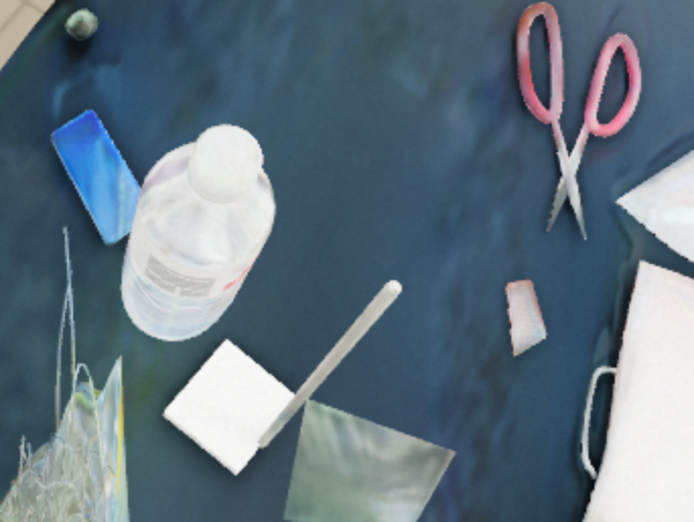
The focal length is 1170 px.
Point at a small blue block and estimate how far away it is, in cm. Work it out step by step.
Pixel: (118, 208)
Edge pixels: (77, 189), (125, 164)
Size in the image = sqrt((125 - 77)**2 + (189 - 164)**2) = 54 px
Real size ~ 3.3 cm
Depth = focal length * real size / size in the image = 1170 * 3.3 / 54 = 71.5 cm
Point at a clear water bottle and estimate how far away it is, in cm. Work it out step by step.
Pixel: (183, 281)
Edge pixels: (131, 223), (249, 268)
Size in the image = sqrt((249 - 131)**2 + (268 - 223)**2) = 126 px
Real size ~ 6.3 cm
Depth = focal length * real size / size in the image = 1170 * 6.3 / 126 = 58.5 cm
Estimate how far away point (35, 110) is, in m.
0.729
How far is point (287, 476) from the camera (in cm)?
69.6
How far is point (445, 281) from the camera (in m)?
0.777
